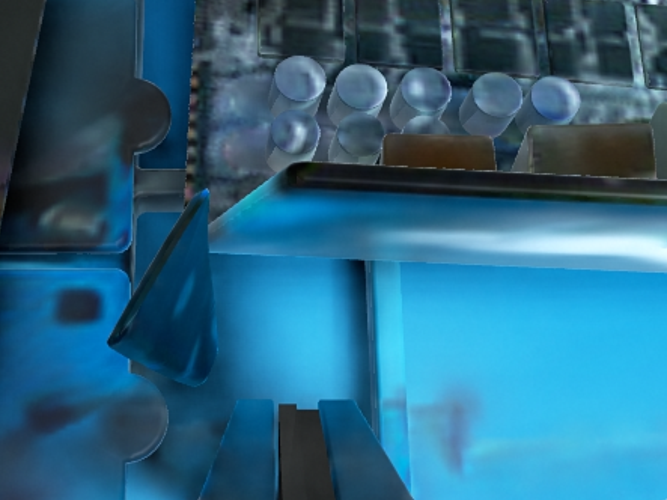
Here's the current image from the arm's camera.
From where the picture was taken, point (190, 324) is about 5.4 in away.
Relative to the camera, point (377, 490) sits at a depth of 4.0 in.
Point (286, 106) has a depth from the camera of 6.0 in.
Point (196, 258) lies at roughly 5.1 in from the camera.
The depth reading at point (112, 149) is 6.1 in.
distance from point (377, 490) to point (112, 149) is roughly 2.8 in
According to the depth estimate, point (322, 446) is 4.6 in from the camera.
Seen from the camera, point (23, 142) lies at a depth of 6.1 in.
